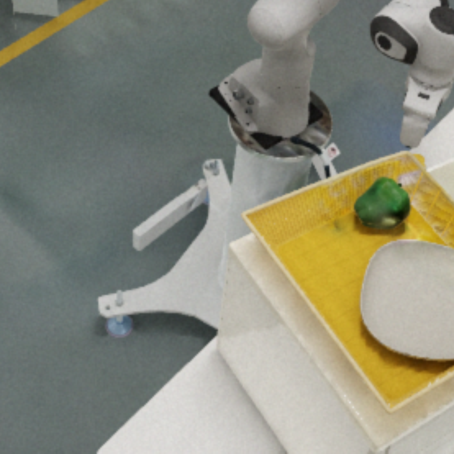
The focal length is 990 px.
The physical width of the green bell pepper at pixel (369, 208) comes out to 0.1 m.
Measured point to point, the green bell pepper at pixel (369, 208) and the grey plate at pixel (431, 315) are 0.2 m apart.
